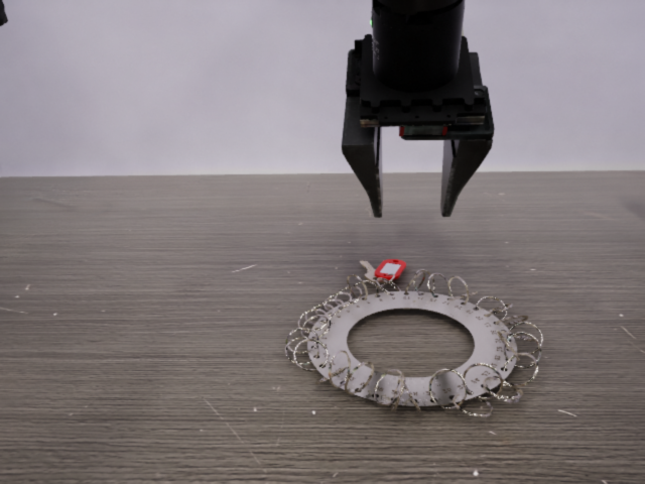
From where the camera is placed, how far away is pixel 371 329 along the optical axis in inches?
16.50

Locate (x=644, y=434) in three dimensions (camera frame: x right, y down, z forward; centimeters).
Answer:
(17.3, 10.3, 31.0)

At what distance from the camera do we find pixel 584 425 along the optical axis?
1.043 feet

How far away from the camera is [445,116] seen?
367 mm

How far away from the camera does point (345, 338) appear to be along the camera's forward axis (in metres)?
0.40

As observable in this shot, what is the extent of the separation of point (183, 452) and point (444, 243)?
0.34m

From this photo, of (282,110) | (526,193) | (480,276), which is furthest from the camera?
(282,110)

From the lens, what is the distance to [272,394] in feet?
1.15

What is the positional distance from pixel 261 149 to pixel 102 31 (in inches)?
10.82

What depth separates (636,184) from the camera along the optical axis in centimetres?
73.4

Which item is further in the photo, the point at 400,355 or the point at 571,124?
the point at 571,124

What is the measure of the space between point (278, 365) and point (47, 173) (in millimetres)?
681

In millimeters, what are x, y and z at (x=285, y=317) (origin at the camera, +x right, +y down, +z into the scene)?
(-28, 57, 439)

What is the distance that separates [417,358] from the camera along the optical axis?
0.38 metres

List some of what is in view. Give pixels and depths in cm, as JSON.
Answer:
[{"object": "silver keyring", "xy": [490, 354], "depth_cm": 37.4}]

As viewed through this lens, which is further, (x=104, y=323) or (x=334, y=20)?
(x=334, y=20)

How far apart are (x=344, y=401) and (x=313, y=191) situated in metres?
0.43

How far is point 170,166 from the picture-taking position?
34.71 inches
